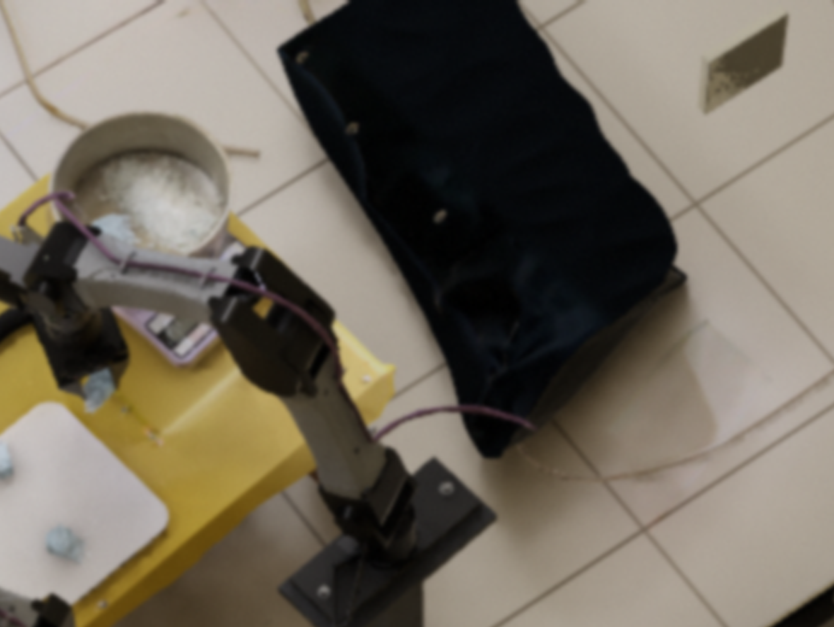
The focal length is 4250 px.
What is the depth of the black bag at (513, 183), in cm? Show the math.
True size ~ 27.8 cm
Edge pixels: (388, 248), (604, 136)
Apparent size = sqrt((604 - 388)**2 + (248 - 136)**2) = 243 px
Distance = focal length * true size / apparent size = 4250 * 27.8 / 243 = 486.2 cm
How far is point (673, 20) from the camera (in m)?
5.04
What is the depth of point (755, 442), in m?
4.79
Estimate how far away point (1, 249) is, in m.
4.30
